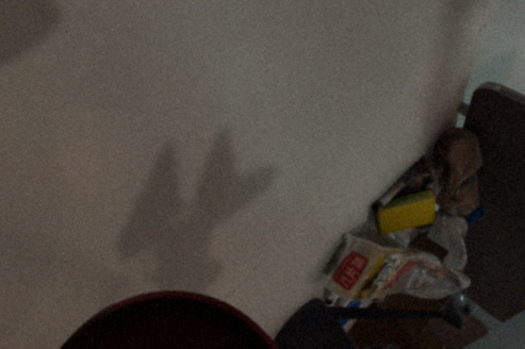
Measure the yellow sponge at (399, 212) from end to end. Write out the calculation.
True size ≈ 11.1 cm
Endpoints: (375, 219), (435, 204)
Apparent size = √((435 - 375)² + (219 - 204)²) = 62 px
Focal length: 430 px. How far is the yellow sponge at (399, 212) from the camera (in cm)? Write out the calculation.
Distance from the camera = focal length · true size / apparent size = 430 · 11.1 / 62 = 77.0 cm
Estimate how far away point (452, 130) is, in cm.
81.8
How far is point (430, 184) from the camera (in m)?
0.795
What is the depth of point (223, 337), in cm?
8.3
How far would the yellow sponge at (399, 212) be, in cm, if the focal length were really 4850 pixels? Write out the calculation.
Distance from the camera = focal length · true size / apparent size = 4850 · 11.1 / 62 = 868.3 cm
